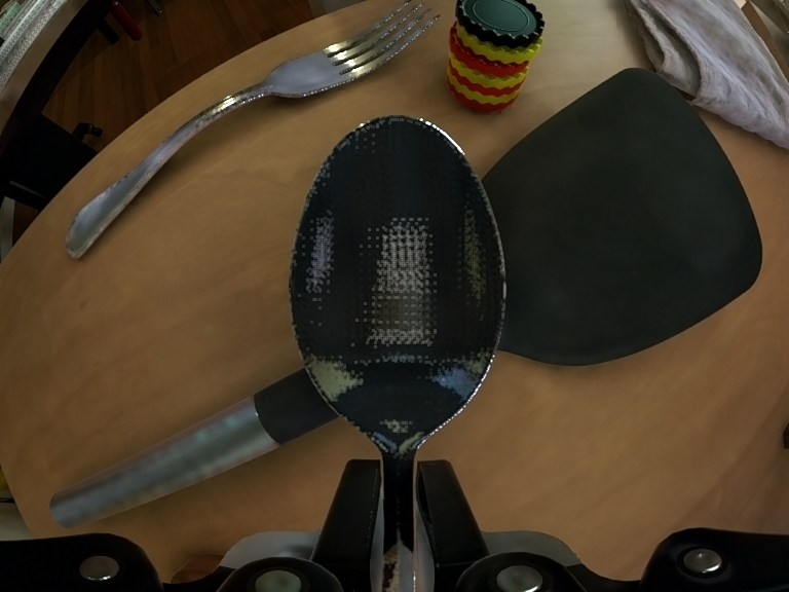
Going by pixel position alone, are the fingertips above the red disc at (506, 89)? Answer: no
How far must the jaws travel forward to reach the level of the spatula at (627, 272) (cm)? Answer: 2.7 cm
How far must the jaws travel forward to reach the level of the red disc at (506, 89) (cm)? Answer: 3.6 cm
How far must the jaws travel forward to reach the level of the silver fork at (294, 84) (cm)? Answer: 4.7 cm
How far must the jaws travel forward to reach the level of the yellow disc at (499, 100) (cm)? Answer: 4.2 cm
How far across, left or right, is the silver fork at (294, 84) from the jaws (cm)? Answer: 4.3 cm left
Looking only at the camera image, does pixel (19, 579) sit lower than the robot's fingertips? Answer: yes
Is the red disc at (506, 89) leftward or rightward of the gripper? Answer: right
